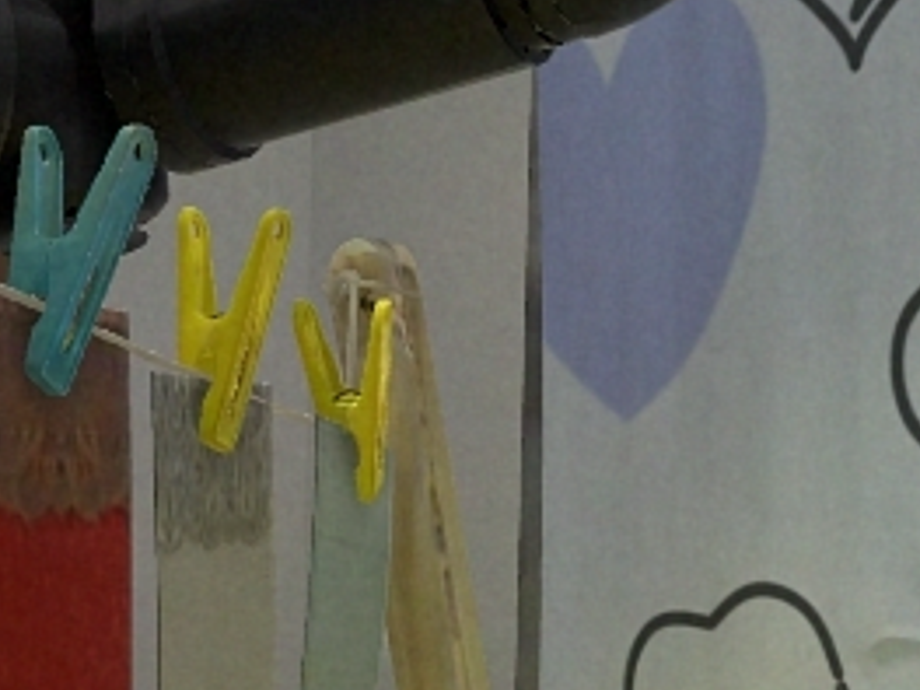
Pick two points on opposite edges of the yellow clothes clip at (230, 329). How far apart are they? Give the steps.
Actual span ≈ 2.1 cm
Opposite edges: (178, 329), (265, 329)
Span in pixels = 265 − 178 = 87 px
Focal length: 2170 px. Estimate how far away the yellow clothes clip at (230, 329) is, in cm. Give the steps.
Depth = focal length × actual span ÷ span in pixels = 2170 × 2.1 ÷ 87 = 52.4 cm
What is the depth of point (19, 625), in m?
0.43
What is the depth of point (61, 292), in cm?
42.9
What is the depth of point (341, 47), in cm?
82.6
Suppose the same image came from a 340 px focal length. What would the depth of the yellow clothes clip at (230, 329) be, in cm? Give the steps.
Depth = focal length × actual span ÷ span in pixels = 340 × 2.1 ÷ 87 = 8.2 cm
